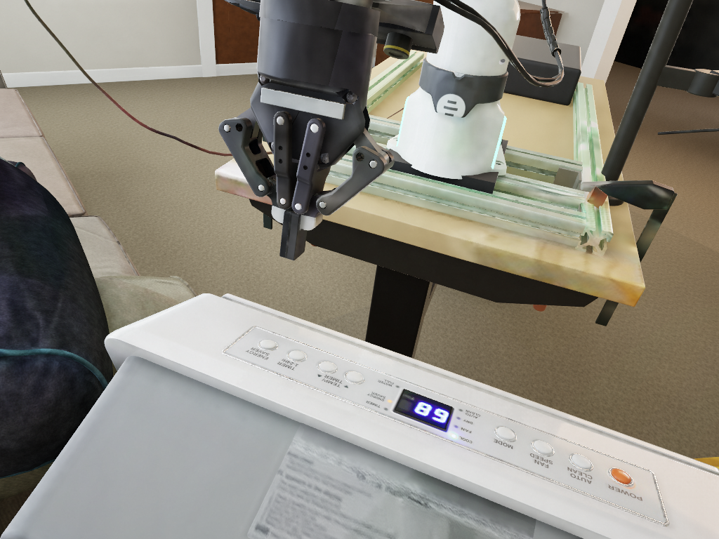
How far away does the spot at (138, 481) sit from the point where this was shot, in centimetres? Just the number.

31.8

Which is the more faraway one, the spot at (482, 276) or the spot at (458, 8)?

spot at (482, 276)

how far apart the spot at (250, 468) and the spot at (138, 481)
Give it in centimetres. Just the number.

7.1

